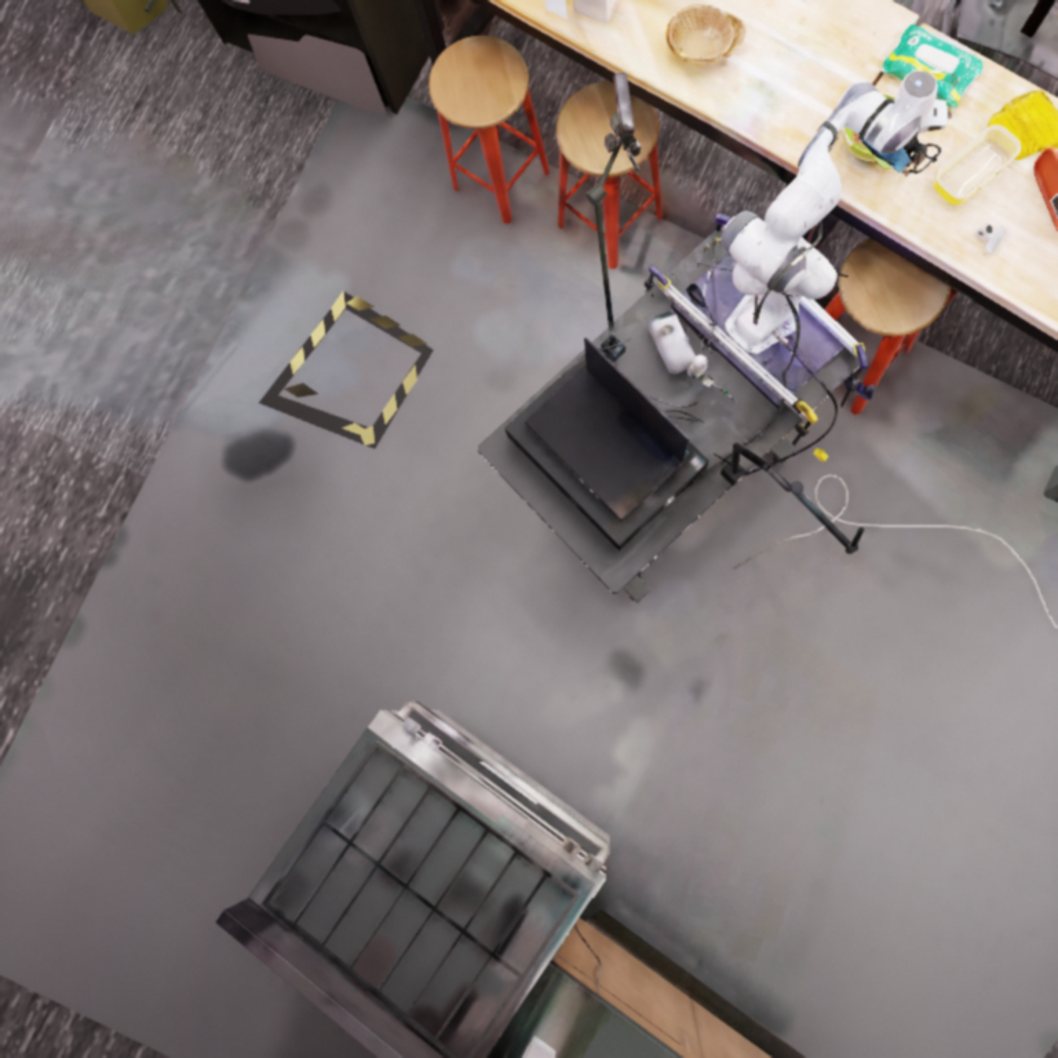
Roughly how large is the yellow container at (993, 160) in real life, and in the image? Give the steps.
Physical span ~ 24.9 cm
Edge pixels: (939, 195), (1012, 134)
Apparent span = sqrt((1012 - 939)**2 + (195 - 134)**2) = 95 px
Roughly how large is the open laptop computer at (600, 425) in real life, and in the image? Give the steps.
Physical span ~ 40.0 cm
Edge pixels: (562, 387), (659, 484)
Apparent span = sqrt((659 - 562)**2 + (484 - 387)**2) = 137 px
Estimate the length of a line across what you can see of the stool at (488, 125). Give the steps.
Physical span ~ 71.6 cm
Edge pixels: (469, 37), (509, 222)
Apparent span = sqrt((509 - 469)**2 + (222 - 37)**2) = 189 px
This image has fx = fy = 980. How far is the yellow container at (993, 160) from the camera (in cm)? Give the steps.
Depth = focal length * physical span / apparent span = 980 * 24.9 / 95 = 256.9 cm
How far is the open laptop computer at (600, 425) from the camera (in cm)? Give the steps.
Depth = focal length * physical span / apparent span = 980 * 40.0 / 137 = 286.1 cm
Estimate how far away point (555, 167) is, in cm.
395.5
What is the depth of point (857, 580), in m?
3.562
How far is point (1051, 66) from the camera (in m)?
3.580
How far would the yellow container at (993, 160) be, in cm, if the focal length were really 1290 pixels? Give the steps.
Depth = focal length * physical span / apparent span = 1290 * 24.9 / 95 = 338.1 cm
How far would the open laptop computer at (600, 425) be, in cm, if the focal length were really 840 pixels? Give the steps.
Depth = focal length * physical span / apparent span = 840 * 40.0 / 137 = 245.3 cm
